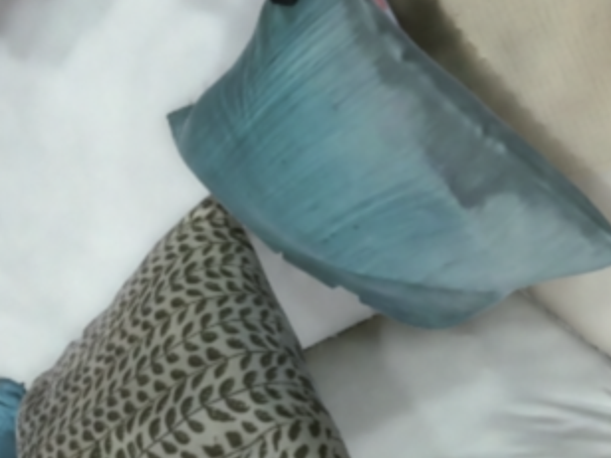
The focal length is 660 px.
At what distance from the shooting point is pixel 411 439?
2.156ft

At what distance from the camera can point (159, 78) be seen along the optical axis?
760mm

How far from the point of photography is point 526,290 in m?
0.71

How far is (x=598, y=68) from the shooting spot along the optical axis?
0.51 metres

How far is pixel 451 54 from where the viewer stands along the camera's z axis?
0.58 metres

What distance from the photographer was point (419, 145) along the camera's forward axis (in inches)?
19.50

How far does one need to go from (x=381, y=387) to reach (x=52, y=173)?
0.49 meters

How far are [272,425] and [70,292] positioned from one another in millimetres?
469

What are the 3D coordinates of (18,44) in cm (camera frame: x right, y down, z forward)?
(-37.2, -22.9, 77.1)

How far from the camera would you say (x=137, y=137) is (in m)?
0.79

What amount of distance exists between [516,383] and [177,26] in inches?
21.42

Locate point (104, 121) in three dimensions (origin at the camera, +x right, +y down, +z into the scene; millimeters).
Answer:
(-252, -130, 788)

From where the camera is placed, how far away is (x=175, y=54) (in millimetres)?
748
